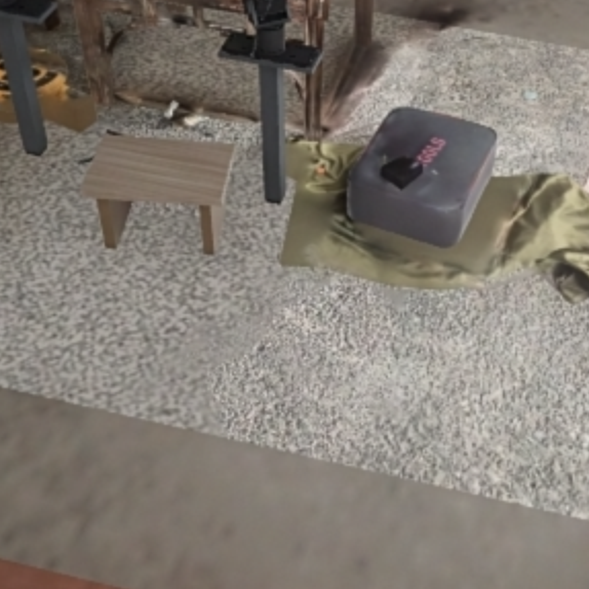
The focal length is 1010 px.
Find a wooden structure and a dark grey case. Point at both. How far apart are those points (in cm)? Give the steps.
Wooden structure: at (140, 167), depth ~ 221.0 cm
Dark grey case: at (452, 185), depth ~ 229.9 cm
Gap across the image ~ 68.8 cm
Depth gap = 229.9 - 221.0 = 8.9 cm
Straight-line distance = sqrt(gap across the image**2 + depth gap**2) = sqrt(68.8**2 + 8.9**2) = 69.4 cm
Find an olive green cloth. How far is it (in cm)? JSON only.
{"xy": [565, 245], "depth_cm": 235.9}
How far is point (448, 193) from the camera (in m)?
2.274
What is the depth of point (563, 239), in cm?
237.3
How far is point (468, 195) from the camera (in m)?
2.278
